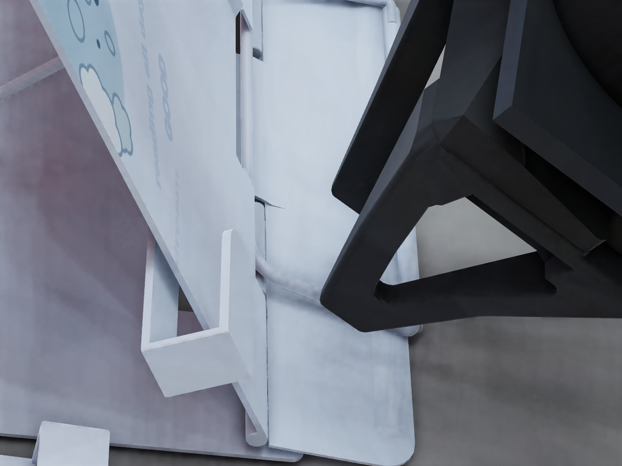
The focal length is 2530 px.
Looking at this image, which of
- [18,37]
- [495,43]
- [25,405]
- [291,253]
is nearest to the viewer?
[495,43]

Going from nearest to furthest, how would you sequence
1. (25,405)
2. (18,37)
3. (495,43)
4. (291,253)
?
1. (495,43)
2. (25,405)
3. (291,253)
4. (18,37)

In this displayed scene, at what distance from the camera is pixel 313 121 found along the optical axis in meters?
0.67

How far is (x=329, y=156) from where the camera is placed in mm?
662

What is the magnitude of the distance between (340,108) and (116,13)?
143mm

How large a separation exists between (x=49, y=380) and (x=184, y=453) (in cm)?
3.6

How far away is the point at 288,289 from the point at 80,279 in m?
0.05

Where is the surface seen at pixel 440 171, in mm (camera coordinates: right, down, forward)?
(27, -13, 531)

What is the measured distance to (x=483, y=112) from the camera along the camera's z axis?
0.53 meters

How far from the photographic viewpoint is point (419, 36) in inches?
22.94

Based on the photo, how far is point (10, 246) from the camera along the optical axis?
0.62 metres

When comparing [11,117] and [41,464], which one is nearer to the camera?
[41,464]

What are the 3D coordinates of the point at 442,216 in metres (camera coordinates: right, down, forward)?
(0.034, -0.004, 0.659)

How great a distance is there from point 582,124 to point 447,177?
1.32 inches

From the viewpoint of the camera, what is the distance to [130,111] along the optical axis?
535 mm

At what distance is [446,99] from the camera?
1.744ft

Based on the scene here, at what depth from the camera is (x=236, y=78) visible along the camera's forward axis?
66.7 centimetres

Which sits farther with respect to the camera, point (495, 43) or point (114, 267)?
point (114, 267)

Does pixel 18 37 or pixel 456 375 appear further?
pixel 18 37

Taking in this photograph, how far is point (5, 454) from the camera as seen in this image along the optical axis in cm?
58.1

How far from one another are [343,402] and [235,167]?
0.06m

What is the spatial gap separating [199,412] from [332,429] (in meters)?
0.03

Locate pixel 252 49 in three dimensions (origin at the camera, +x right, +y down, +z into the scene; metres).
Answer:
(-0.016, -0.049, 0.677)
